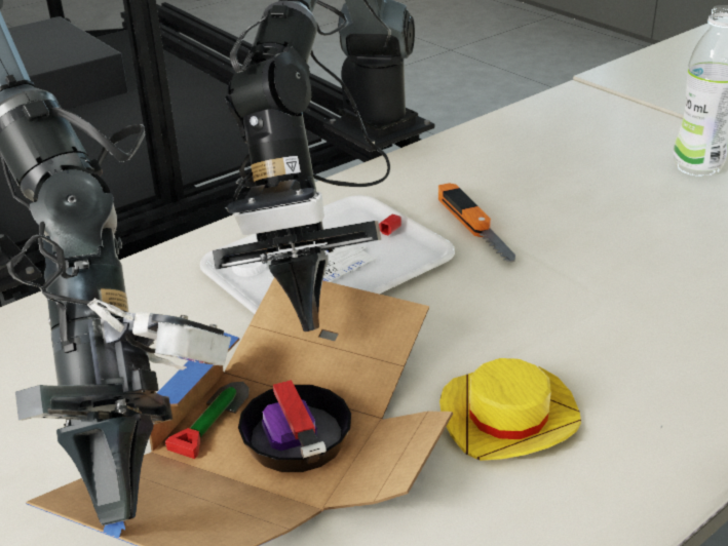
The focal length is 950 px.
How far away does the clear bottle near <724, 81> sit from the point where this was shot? I'd estimate 121.0 centimeters.
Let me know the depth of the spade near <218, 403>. It's roughly 90.1 centimeters from the lens.
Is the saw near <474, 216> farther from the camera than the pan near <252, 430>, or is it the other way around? The saw, it's more distant.
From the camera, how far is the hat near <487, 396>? I'd say 86.0 centimeters.
